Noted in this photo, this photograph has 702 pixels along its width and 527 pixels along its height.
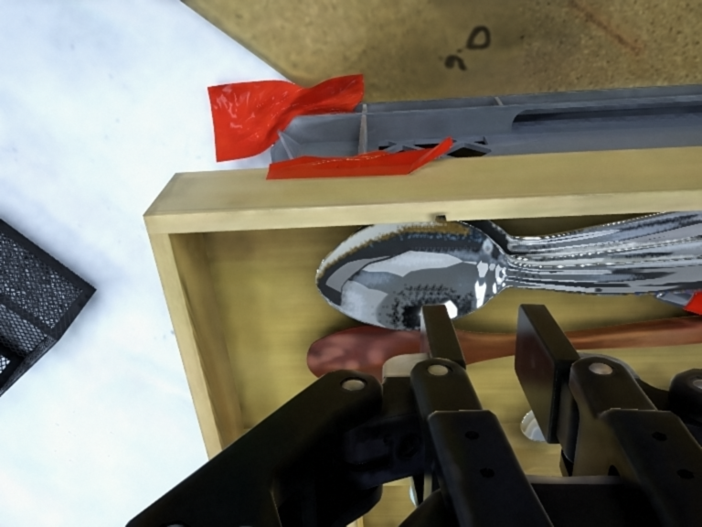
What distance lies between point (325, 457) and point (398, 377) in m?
0.024

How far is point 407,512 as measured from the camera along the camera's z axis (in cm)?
35.4

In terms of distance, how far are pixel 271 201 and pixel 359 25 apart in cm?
15.8

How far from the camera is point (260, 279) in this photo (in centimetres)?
27.0

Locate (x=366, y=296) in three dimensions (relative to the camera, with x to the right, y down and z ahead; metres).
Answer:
(0.007, 0.015, 0.251)

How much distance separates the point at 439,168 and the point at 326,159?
50 millimetres

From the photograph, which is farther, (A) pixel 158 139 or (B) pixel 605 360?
(A) pixel 158 139

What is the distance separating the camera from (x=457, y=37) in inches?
12.80

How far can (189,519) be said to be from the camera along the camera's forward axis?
0.082 m

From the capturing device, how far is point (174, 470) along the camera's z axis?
500 millimetres

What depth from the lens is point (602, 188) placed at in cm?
20.6

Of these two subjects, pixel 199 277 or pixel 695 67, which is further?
pixel 695 67

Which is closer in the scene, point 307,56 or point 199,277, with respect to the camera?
point 199,277

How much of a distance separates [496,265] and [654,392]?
0.122 meters

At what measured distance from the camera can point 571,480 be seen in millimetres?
93

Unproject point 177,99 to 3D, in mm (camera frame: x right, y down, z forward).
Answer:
(-102, -97, 340)

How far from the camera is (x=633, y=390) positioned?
11.2 centimetres

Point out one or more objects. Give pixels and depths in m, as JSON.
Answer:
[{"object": "black mesh basket", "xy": [16, 371], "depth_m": 0.433}, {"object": "serving spoon", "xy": [395, 264], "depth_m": 0.248}]
